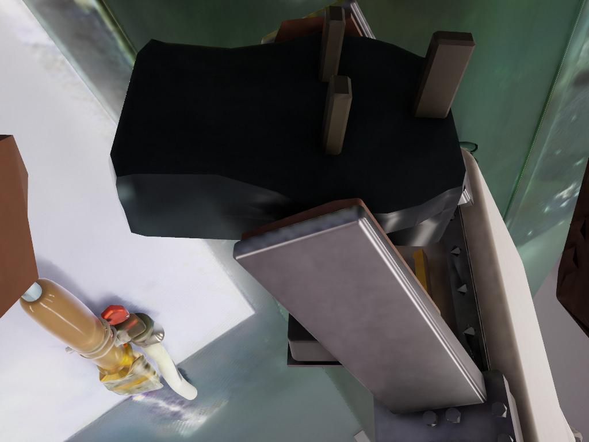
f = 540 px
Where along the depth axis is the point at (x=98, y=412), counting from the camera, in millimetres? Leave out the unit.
588
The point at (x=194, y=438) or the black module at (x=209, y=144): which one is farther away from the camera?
point at (x=194, y=438)
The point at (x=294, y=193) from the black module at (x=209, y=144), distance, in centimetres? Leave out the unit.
2.1
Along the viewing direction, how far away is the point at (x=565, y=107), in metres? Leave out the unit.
0.716
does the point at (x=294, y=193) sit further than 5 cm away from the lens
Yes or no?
yes
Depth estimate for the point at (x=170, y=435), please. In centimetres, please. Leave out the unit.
78.0
